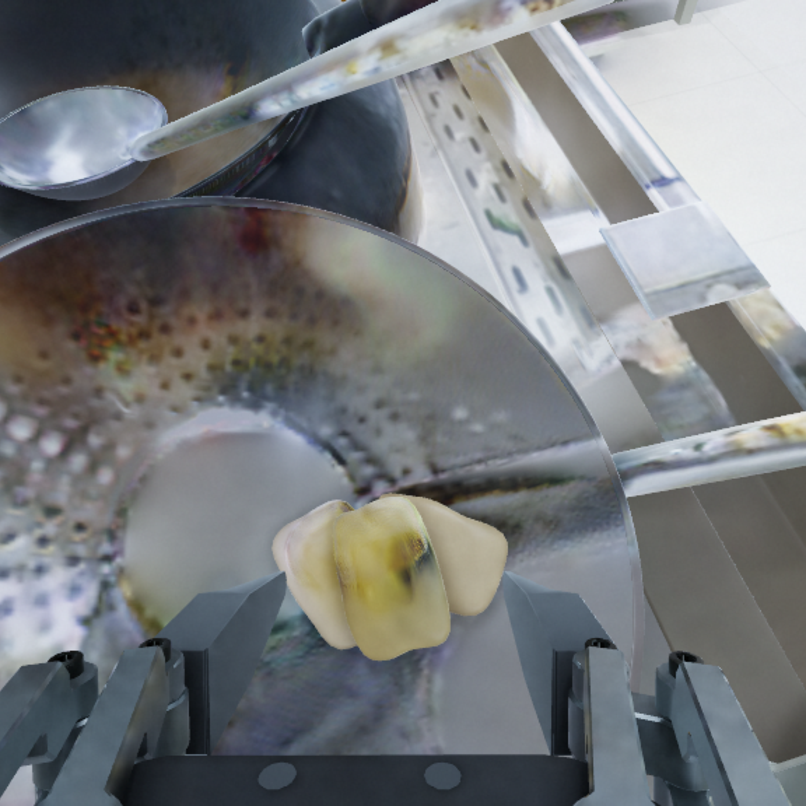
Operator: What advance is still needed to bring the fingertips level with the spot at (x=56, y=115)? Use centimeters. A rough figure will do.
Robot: 23
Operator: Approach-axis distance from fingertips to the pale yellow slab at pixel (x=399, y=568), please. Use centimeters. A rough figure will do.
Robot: 10
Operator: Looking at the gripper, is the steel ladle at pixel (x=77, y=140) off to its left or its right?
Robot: left
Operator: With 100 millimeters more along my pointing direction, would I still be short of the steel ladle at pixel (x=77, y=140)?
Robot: Yes
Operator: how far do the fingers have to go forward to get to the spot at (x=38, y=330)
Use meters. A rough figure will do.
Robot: 0.06
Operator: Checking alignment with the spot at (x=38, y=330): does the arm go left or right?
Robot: left
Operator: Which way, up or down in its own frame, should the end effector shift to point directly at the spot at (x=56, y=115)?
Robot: up
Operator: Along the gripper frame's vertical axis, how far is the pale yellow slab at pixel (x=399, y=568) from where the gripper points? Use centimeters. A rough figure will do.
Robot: down: 3
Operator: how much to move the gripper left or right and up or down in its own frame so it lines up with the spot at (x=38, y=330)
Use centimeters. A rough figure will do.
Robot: left: 15, then up: 8
